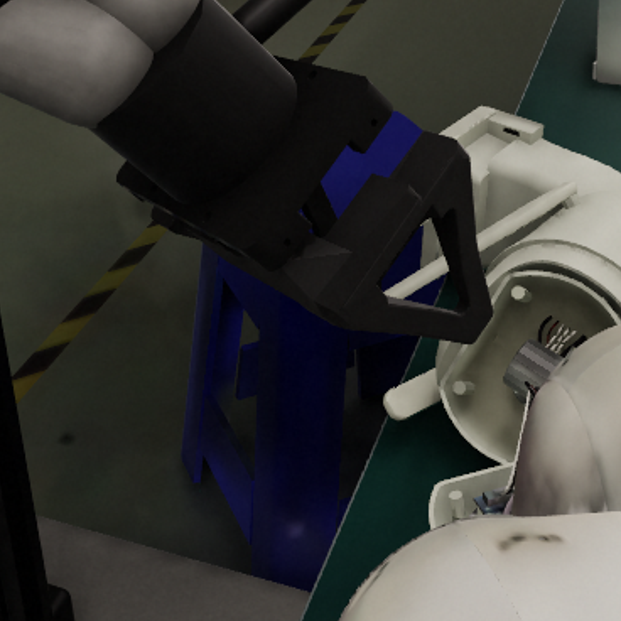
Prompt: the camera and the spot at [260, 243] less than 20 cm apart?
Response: nope

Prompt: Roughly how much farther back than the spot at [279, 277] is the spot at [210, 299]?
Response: 107.4 cm

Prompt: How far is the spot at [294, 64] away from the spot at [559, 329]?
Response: 22.7 cm

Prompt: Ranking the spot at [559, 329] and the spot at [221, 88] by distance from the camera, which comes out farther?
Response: the spot at [559, 329]

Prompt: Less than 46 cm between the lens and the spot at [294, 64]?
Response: yep

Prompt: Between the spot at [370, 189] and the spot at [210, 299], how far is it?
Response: 108.6 cm

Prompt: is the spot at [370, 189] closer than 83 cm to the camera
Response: yep

